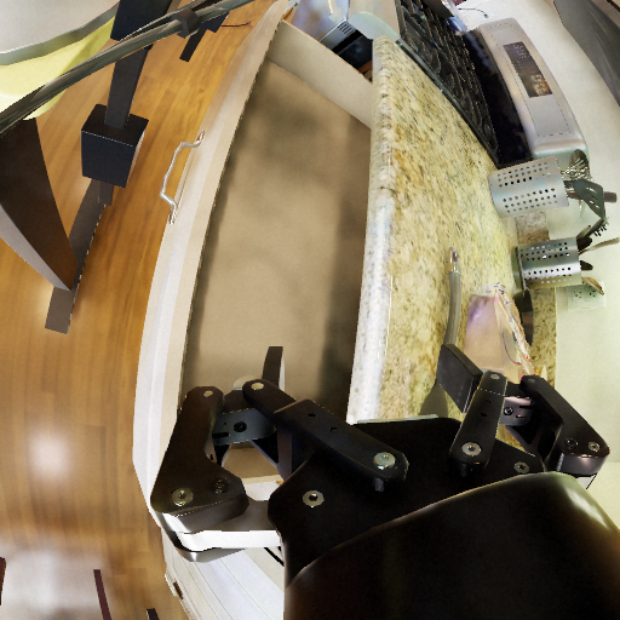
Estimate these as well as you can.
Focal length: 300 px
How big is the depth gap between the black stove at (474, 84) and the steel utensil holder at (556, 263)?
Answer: 11.3 cm
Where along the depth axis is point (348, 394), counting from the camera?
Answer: 48.4 cm
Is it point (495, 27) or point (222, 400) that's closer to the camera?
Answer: Point (222, 400)
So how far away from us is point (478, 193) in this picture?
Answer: 51.4 cm
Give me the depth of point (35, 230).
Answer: 28.2 cm
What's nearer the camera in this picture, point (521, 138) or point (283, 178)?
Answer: Point (283, 178)
